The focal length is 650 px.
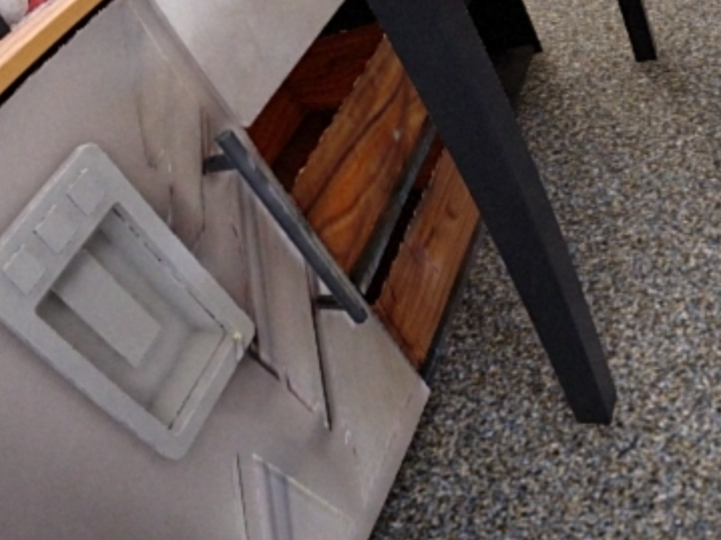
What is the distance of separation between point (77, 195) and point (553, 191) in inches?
25.71

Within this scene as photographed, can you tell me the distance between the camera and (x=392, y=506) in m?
0.65

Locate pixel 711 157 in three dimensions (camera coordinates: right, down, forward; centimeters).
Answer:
(45.0, -13.0, 73.4)

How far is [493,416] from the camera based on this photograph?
66.6 cm

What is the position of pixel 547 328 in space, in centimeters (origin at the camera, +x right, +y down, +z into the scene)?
(14.8, 4.8, 49.9)

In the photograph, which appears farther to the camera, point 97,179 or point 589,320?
point 589,320

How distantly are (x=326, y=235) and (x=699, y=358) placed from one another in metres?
0.39

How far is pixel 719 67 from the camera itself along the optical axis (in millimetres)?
825

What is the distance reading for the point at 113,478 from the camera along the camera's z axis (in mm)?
391

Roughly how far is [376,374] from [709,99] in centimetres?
60.3

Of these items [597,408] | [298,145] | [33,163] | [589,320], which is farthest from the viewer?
[298,145]

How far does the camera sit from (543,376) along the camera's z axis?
26.29 inches

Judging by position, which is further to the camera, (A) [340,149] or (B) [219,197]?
(A) [340,149]

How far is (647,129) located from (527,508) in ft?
1.77

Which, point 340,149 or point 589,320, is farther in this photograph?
point 340,149

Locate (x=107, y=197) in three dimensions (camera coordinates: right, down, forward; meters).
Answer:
(-0.154, -0.042, 0.372)

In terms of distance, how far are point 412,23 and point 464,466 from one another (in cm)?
46.7

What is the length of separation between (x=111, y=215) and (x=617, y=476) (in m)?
0.49

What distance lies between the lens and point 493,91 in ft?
1.19

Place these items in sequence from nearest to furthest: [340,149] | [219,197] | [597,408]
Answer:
[219,197], [597,408], [340,149]

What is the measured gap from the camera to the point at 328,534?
0.57m

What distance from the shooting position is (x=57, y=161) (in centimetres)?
35.7

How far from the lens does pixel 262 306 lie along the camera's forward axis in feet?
1.66
